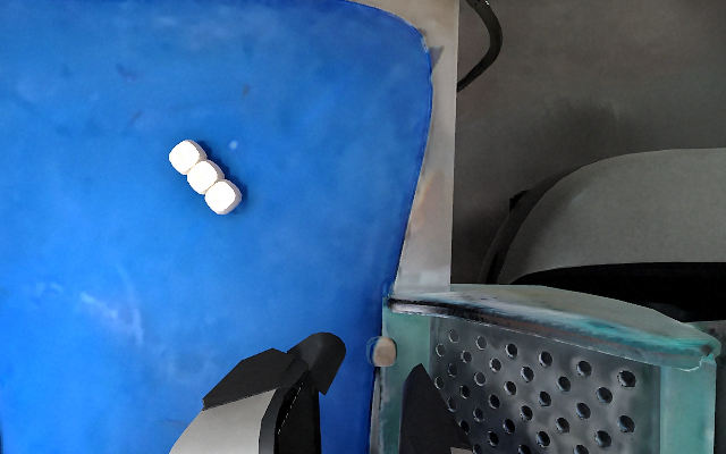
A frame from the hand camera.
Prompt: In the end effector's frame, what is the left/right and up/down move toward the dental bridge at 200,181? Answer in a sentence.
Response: Pointing the fingers straight at the dental bridge at 200,181 calls for a shift of 5.1 cm to the left and 4.0 cm up.

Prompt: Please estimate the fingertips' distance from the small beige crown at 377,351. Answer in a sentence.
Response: Right now, the small beige crown at 377,351 is 2.3 cm from the gripper tips.

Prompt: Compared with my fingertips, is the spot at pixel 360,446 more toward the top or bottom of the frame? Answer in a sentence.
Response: The spot at pixel 360,446 is nearer the bottom of the frame than the fingertips.

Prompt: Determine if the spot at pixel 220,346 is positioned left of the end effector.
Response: yes

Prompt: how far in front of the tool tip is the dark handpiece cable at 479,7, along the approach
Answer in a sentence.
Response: Looking down the gripper's axis, the fingertips are behind the dark handpiece cable at 479,7 by 7.7 cm.

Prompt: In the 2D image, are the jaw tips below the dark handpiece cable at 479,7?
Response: Yes.

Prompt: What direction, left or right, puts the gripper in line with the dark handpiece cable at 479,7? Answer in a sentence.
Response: To line up with the dark handpiece cable at 479,7, the gripper must shift right.

